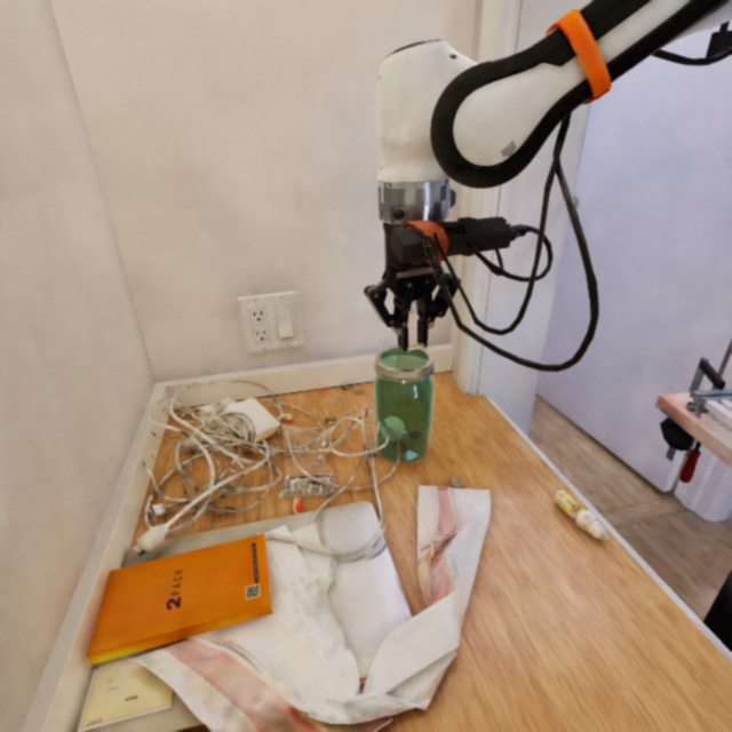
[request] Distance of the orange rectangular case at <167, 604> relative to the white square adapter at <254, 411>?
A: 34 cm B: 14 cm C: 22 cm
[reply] A
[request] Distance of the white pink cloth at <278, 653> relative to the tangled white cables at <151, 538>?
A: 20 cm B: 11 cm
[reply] A
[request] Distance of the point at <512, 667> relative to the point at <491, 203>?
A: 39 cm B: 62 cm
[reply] B
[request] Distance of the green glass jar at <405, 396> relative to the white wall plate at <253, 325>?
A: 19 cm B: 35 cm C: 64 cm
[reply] B
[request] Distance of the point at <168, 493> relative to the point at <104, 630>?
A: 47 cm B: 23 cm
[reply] B
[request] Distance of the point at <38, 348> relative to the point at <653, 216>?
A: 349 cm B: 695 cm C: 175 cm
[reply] C
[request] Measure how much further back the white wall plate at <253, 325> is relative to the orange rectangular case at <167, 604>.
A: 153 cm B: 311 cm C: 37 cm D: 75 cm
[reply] C
